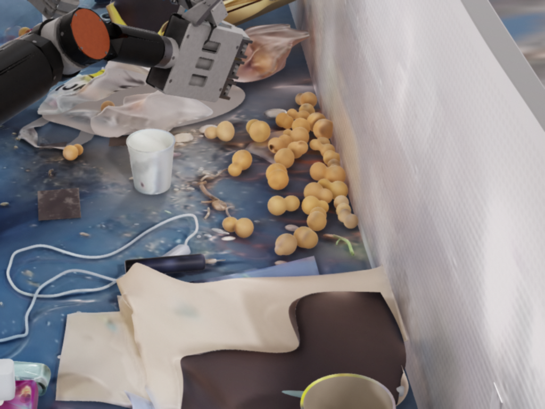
If I'm looking through this camera, how far away is the dried brown plant near (218, 205)?
Answer:
approx. 1.89 m
What's the depth to the white charger cable near (187, 251)?
Answer:
approx. 1.78 m
What's the range from the camera to point (189, 41)?
Answer:
approx. 1.70 m
How far off is the dried brown plant near (218, 205) from point (83, 348)?
Answer:
approx. 0.37 m
please estimate depth for point (387, 280)
Answer:
approx. 1.66 m
1 m — is point (176, 62) closer than that to the camera? (Y/N)
Answer:
N
At what distance from the camera does point (162, 405) appear?
Answer:
approx. 1.50 m
